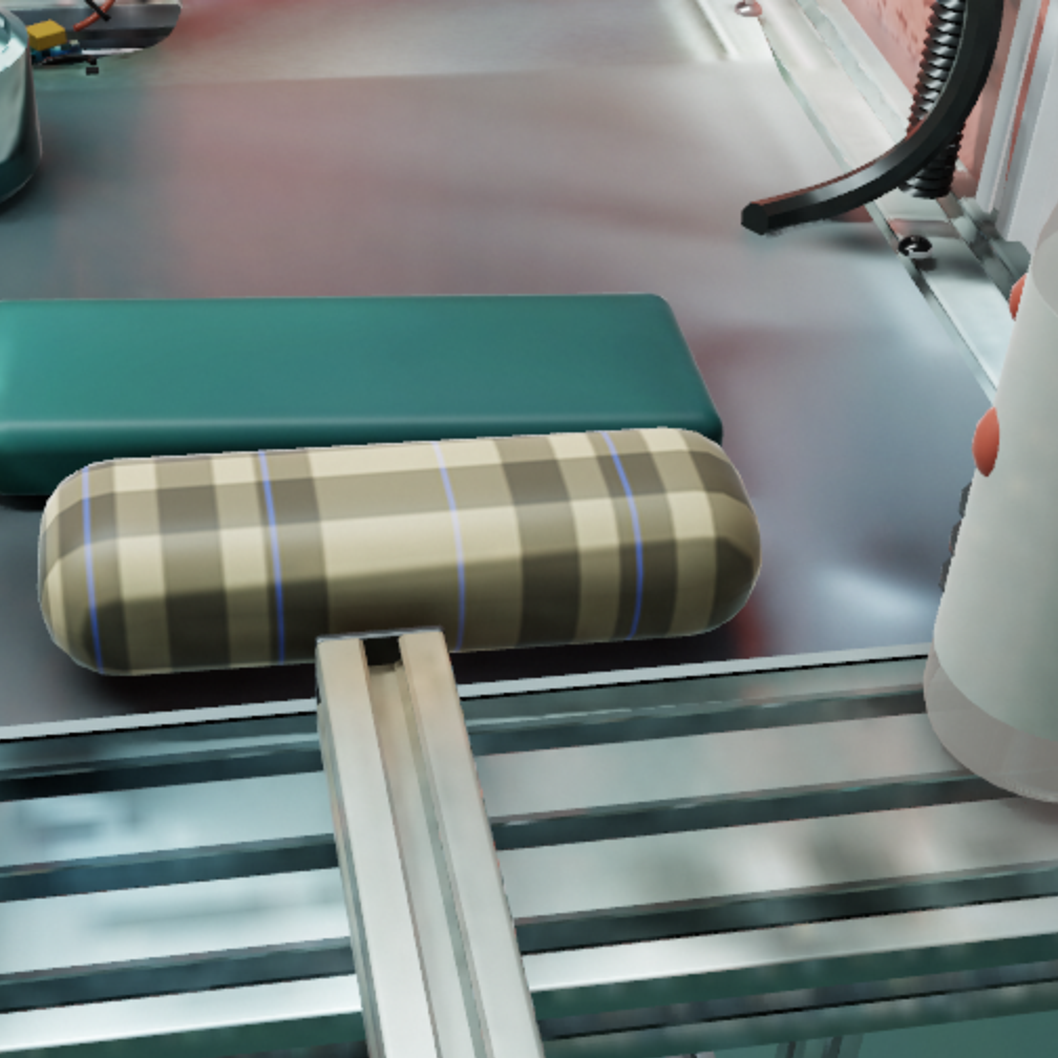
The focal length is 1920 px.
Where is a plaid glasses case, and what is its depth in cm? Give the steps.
Position in the image: (244, 580)
Opposite edges: (38, 573), (757, 522)
Size in pixels = √((757 - 38)² + (573 - 522)²) = 721 px
Physical size ≈ 16.9 cm
Distance from the camera = focal length × physical size / size in pixels = 1920 × 16.9 / 721 = 45.0 cm
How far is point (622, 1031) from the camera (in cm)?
42.0
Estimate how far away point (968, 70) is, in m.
0.607
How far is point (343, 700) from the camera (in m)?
0.425
